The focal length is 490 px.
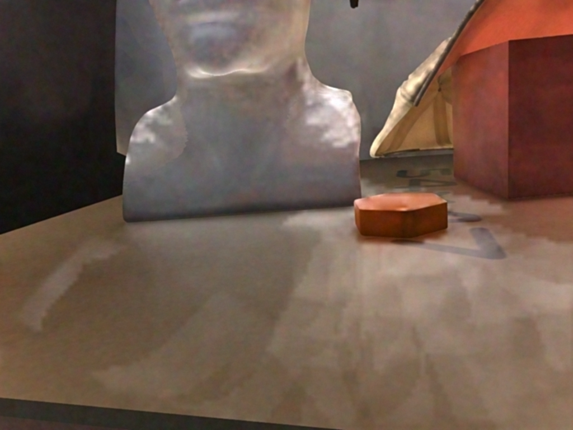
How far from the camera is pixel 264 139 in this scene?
35.0 cm

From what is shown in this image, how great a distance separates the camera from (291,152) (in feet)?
1.139

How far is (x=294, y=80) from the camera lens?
14.37 inches

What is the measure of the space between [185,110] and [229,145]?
48mm

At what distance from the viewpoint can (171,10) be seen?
0.307 metres

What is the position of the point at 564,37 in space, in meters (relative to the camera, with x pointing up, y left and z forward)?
(0.107, -0.168, 0.293)

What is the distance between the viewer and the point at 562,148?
30.7cm

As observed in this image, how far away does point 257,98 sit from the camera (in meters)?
0.351

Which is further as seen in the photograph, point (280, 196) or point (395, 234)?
point (280, 196)

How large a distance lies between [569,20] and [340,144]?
0.666ft

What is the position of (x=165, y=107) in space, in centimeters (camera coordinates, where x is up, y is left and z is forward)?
(8.6, 9.7, 39.1)

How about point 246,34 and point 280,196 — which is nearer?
point 246,34

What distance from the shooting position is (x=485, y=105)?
33.5cm

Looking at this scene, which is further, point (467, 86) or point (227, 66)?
point (467, 86)

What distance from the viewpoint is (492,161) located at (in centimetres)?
33.3

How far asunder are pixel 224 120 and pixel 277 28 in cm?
7.3

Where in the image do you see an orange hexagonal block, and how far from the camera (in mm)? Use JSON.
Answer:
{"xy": [408, 224], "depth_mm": 249}

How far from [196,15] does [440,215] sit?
0.605 ft
